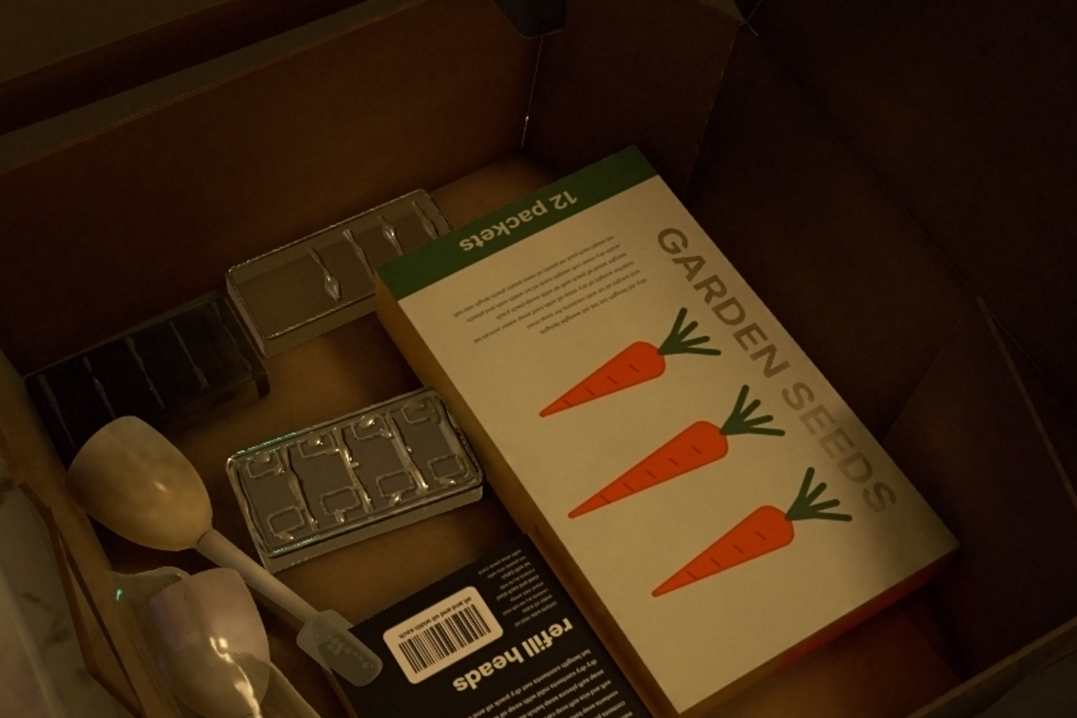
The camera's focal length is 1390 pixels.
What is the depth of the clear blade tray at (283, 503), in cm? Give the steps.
Physical size ~ 8.1 cm
Edges: (244, 516), (467, 437)
Apparent size = sqrt((467 - 244)**2 + (516 - 437)**2) = 237 px
Distance from the camera = focal length * physical size / apparent size = 1390 * 8.1 / 237 = 47.5 cm
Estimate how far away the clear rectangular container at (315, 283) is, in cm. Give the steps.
Physical size ~ 8.6 cm
Edges: (241, 316), (450, 226)
Apparent size = sqrt((450 - 241)**2 + (316 - 226)**2) = 228 px
Distance from the camera = focal length * physical size / apparent size = 1390 * 8.6 / 228 = 52.4 cm
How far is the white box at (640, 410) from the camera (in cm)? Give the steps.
Physical size ~ 19.1 cm
Edges: (486, 213), (824, 644)
Apparent size = sqrt((824 - 486)**2 + (644 - 213)**2) = 548 px
Distance from the camera = focal length * physical size / apparent size = 1390 * 19.1 / 548 = 48.4 cm
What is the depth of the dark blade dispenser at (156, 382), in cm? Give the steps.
Physical size ~ 7.8 cm
Edges: (46, 429), (251, 342)
Apparent size = sqrt((251 - 46)**2 + (429 - 342)**2) = 223 px
Distance from the camera = focal length * physical size / apparent size = 1390 * 7.8 / 223 = 48.6 cm
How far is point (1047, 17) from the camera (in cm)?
46.9
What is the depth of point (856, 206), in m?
0.524
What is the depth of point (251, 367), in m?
0.496
